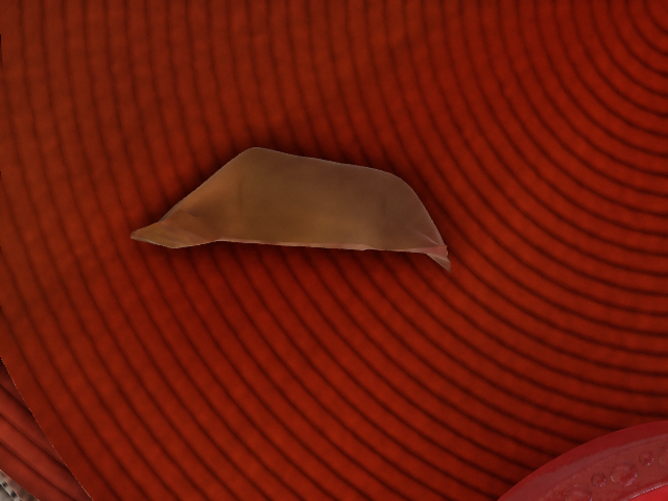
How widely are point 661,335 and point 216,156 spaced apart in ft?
0.381

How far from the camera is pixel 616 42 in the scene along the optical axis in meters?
0.289

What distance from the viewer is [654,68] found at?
0.290 m

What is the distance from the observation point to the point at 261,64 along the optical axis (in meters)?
0.278

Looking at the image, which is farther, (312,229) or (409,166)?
(409,166)

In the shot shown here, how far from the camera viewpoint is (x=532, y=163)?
0.935 ft

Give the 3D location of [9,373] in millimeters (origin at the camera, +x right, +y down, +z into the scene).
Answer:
(-72, 27, 261)

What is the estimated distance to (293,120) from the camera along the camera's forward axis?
0.278 metres

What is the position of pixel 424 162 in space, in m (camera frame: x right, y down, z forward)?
(0.022, -0.021, 0.282)

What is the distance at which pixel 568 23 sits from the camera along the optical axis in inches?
11.35

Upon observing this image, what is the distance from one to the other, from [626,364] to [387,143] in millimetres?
79

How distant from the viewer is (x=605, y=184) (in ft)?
0.940

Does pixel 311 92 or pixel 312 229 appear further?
pixel 311 92

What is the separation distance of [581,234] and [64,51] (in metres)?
0.130

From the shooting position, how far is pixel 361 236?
0.256m

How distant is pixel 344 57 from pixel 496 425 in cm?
9.5
